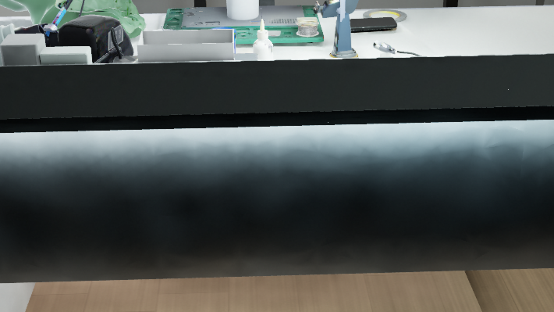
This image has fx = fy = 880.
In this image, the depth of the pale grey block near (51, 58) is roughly 6 feet.
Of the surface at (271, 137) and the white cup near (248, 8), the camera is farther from the white cup near (248, 8).
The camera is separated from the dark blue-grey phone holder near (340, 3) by 7 feet.
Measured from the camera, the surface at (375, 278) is 8 feet away.
